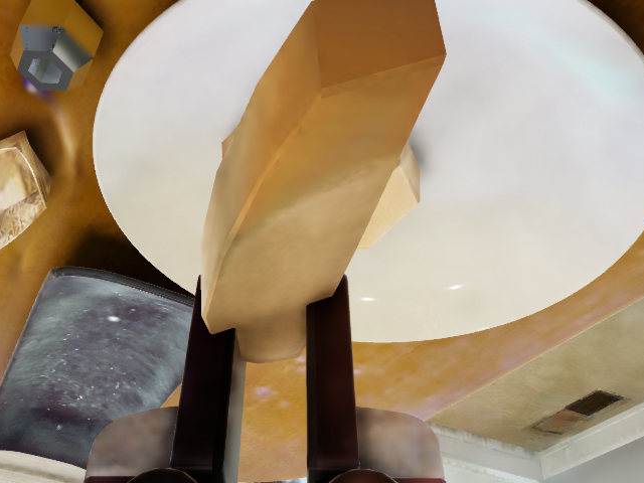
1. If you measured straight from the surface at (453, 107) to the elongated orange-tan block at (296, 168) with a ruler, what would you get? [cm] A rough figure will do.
21
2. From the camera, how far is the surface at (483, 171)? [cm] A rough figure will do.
32
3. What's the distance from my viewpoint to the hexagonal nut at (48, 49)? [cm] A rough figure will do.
25
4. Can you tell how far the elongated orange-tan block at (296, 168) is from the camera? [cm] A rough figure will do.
9
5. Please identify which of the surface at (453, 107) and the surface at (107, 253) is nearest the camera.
surface at (453, 107)
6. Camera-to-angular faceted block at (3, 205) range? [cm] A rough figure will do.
32
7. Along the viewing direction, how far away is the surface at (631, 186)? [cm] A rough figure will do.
29
